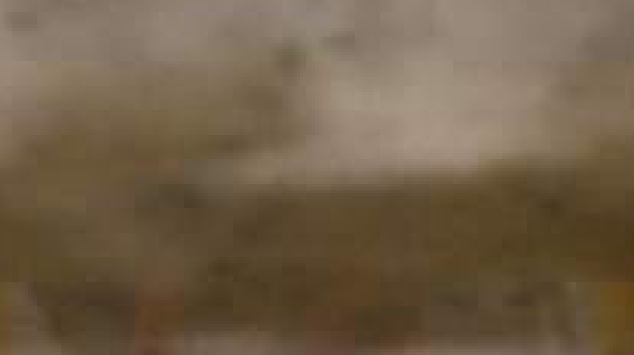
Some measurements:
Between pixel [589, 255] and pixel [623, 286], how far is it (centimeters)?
approx. 0.4 centimetres
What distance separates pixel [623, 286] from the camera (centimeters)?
approx. 10.9 centimetres
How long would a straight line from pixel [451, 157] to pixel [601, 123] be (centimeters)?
approx. 0.9 centimetres
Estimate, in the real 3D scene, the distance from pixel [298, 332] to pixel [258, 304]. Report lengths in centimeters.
approx. 0.4 centimetres
